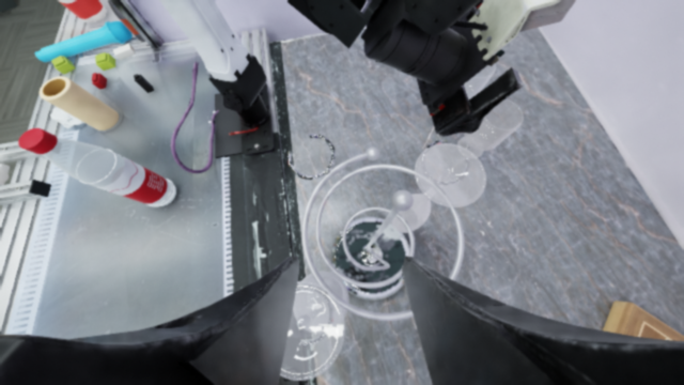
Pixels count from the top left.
<question>Which lies at a shorter distance from the camera: the silver wine glass rack at (370, 273) or the blue cylinder at (47, 55)?</question>
<answer>the silver wine glass rack</answer>
<question>Is the water bottle at (162, 190) in excess of 0.3 m from the lens? Reply YES or NO.</question>
<answer>YES</answer>
<question>Tell which is farther away: the spot at (98, 10) or the clear wine glass at (461, 183).</question>
<answer>the spot at (98, 10)</answer>
<question>Depth reading at the lime toy brick at (66, 65)?</question>
<answer>approx. 0.599 m</answer>
<question>Of the spot at (418, 310) and the spot at (331, 58), which is a longer way from the camera?</question>
<answer>the spot at (331, 58)</answer>
